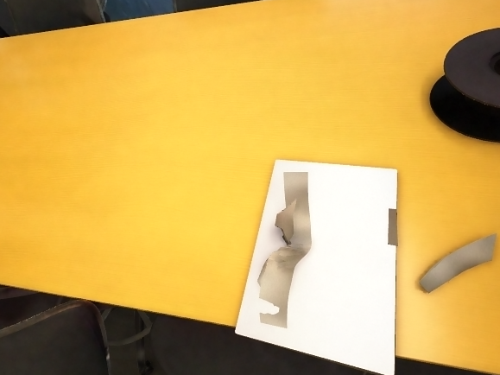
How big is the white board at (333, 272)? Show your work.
Physical size ≈ 30.0 cm
Endpoints: (314, 356), (359, 165)
Apparent size = √((359 - 314)² + (356 - 165)²) = 196 px
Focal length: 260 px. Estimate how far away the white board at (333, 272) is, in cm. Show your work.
Depth = focal length · physical size / apparent size = 260 · 30.0 / 196 = 39.8 cm
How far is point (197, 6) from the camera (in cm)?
89.9
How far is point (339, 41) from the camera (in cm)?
62.9
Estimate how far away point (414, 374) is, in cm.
108.0
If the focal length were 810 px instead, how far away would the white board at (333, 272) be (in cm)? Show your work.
Depth = focal length · physical size / apparent size = 810 · 30.0 / 196 = 124.0 cm
